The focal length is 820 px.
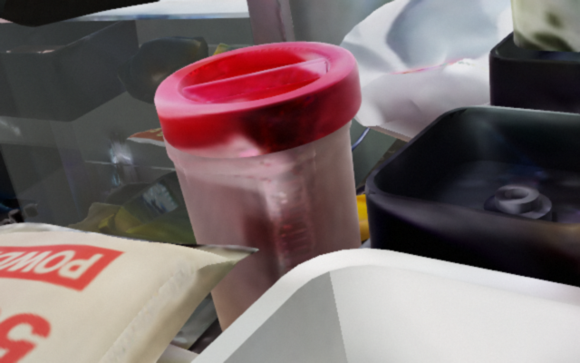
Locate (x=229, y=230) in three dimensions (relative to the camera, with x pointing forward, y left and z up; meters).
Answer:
(0.653, 0.048, -0.039)

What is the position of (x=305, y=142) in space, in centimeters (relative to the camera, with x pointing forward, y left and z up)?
(61.2, -1.2, 2.9)

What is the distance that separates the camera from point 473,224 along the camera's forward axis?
375 mm

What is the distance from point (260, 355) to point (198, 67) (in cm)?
50.1

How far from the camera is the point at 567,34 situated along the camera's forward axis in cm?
52.5

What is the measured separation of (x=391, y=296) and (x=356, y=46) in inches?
24.72

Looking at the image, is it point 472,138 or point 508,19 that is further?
point 508,19

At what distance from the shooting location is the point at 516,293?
0.740 feet

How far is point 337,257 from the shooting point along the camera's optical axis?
0.257 m

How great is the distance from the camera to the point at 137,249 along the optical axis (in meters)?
0.327

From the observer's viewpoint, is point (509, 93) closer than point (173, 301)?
No

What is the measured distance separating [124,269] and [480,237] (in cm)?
16.3

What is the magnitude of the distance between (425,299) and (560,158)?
0.250 m

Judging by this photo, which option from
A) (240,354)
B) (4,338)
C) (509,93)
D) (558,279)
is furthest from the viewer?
(509,93)

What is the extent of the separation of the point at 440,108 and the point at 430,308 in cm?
53.8

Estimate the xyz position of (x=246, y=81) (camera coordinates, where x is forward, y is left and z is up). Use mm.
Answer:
(662, 36, 81)

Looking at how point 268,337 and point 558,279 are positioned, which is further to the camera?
point 558,279

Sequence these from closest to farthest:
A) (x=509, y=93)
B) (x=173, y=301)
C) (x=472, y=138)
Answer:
(x=173, y=301)
(x=472, y=138)
(x=509, y=93)

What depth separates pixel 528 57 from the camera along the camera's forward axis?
0.622m

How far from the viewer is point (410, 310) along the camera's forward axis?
0.249m

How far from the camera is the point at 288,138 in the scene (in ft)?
1.983

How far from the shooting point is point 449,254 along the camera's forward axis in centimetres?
39.0

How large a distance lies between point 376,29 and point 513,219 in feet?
1.709
